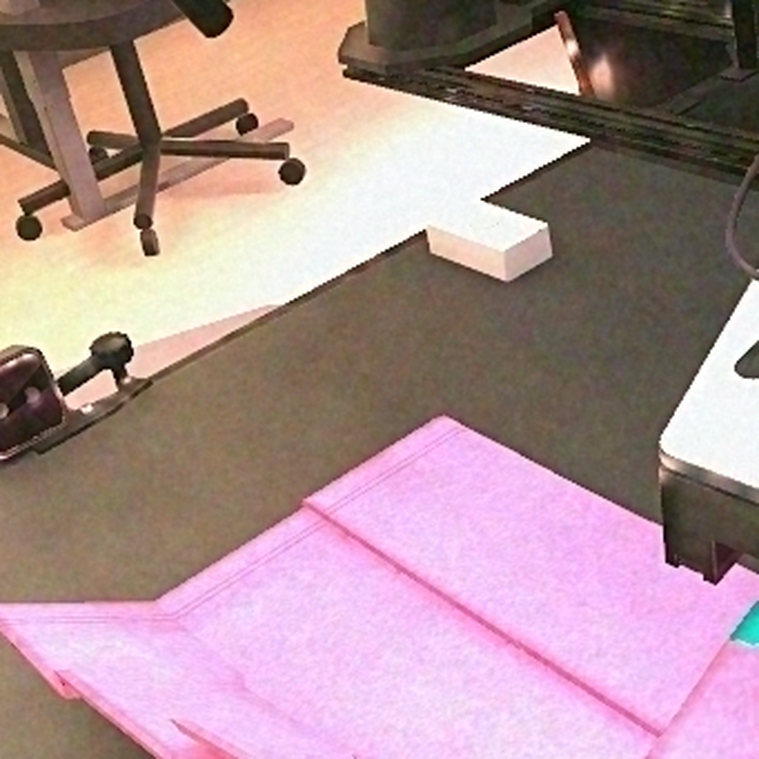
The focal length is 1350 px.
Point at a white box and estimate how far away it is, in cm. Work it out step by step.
Position in the image: (477, 248)
Opposite edges: (429, 219), (547, 259)
Span in the image = √((547 - 429)² + (259 - 219)²) = 125 px
Real span ≈ 7.5 cm
Distance from the camera = focal length · real span / span in the image = 1350 · 7.5 / 125 = 81.0 cm
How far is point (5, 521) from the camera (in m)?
0.649
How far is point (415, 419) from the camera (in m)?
0.651
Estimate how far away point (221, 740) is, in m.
0.400
